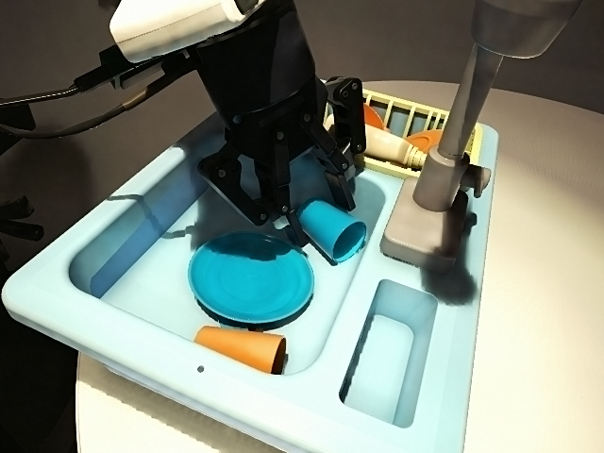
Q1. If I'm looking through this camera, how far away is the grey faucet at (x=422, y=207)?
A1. 320 millimetres

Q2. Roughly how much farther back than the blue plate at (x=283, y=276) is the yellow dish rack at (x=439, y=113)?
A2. 106 millimetres

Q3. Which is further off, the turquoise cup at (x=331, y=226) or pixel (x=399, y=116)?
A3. pixel (x=399, y=116)

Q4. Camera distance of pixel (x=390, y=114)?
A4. 487 millimetres

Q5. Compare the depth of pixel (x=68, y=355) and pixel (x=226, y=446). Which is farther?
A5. pixel (x=68, y=355)

